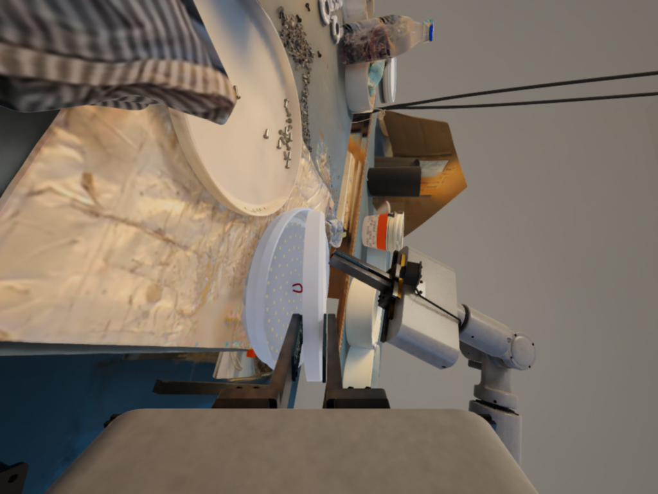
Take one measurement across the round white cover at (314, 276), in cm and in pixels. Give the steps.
Physical size ≈ 14.9 cm
Edges: (314, 210), (314, 381)
Apparent size = 381 − 210 = 171 px
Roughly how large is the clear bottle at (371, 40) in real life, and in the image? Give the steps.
Physical size ≈ 13.9 cm
Edges: (338, 47), (422, 30)
Apparent size = √((422 − 338)² + (47 − 30)²) = 86 px
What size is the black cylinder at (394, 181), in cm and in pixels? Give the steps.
Physical size ≈ 15.0 cm
Edges: (367, 181), (420, 181)
Apparent size = 420 − 367 = 53 px
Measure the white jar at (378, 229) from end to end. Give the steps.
Physical size ≈ 9.9 cm
Edges: (377, 248), (380, 214)
Apparent size = √((380 − 377)² + (248 − 214)²) = 34 px
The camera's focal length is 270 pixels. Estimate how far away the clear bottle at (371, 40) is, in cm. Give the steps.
Depth = focal length × physical size / apparent size = 270 × 13.9 / 86 = 43.6 cm
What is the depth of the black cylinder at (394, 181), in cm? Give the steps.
Depth = focal length × physical size / apparent size = 270 × 15.0 / 53 = 76.4 cm
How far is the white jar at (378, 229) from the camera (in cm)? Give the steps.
Depth = focal length × physical size / apparent size = 270 × 9.9 / 34 = 78.6 cm
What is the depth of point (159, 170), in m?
0.160
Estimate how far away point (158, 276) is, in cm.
16.5
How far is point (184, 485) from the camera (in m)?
0.080
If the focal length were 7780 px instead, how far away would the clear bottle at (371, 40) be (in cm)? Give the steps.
Depth = focal length × physical size / apparent size = 7780 × 13.9 / 86 = 1257.5 cm
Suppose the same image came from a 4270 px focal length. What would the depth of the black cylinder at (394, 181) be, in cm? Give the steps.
Depth = focal length × physical size / apparent size = 4270 × 15.0 / 53 = 1208.5 cm
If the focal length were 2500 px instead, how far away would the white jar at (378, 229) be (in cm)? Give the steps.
Depth = focal length × physical size / apparent size = 2500 × 9.9 / 34 = 727.9 cm
